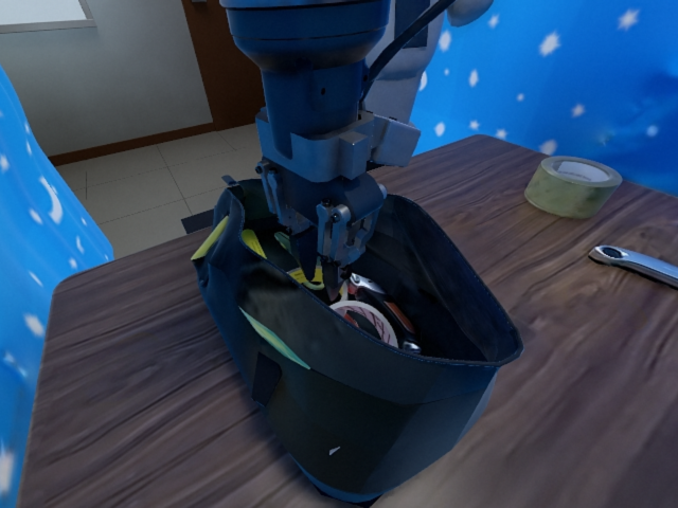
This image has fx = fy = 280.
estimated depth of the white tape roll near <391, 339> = 11.7 inches.
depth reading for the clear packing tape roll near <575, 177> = 22.6 inches.
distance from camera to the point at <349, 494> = 7.7 inches.
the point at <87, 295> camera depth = 14.2 inches.
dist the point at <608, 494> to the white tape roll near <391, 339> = 8.0 inches.
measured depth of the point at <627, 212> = 21.8 inches.
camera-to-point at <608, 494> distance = 9.8 inches.
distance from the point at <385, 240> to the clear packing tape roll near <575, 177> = 18.7 inches.
